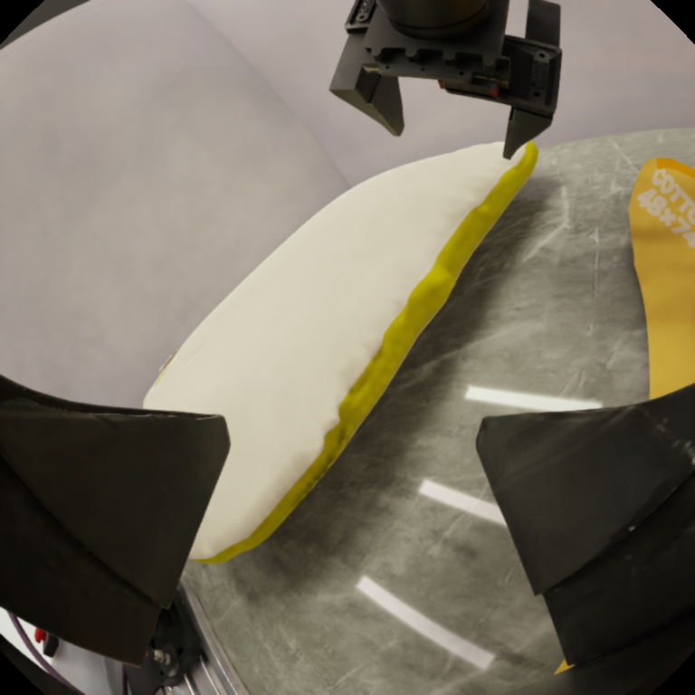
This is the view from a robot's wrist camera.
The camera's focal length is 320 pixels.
[request] Please tell me the depth of pixel (654, 337) as seen from the camera. I need it in millimeters. Digits only.
[reply] 121
[request] what depth is the cream pillow at (266, 350) at
I need it in millimeters. Digits only.
[reply] 211
[request] Pixel (517, 368) and pixel (417, 46): which of them is farther from the lens?
[reply] pixel (517, 368)
